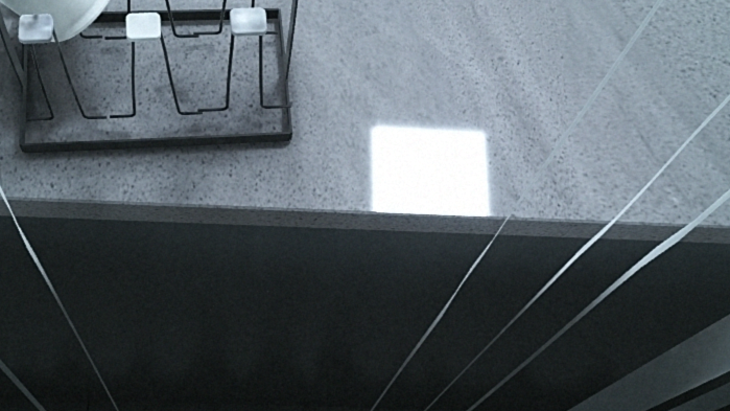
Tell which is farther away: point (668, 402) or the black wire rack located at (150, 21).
The farther one is point (668, 402).
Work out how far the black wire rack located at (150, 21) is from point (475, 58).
approx 330 mm
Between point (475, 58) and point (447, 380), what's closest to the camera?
Point (475, 58) is the nearer one.
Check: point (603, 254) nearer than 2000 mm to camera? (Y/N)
Y
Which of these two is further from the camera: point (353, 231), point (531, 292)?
That would be point (531, 292).
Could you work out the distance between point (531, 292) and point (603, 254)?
approx 128 mm
